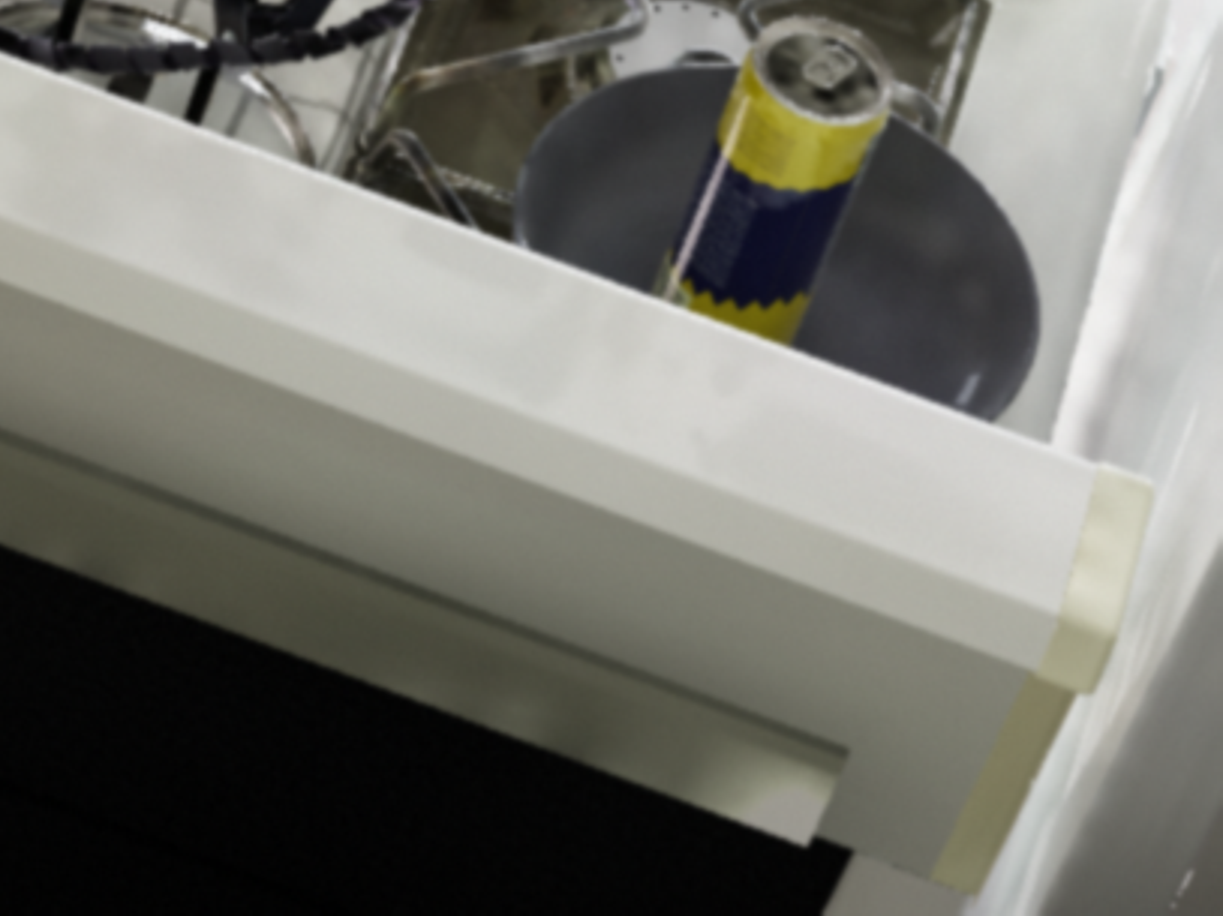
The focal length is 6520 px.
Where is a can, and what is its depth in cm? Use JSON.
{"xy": [785, 232], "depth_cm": 240.3}
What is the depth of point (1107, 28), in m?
2.69
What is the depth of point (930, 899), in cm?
224.4
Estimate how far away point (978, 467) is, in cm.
213.4
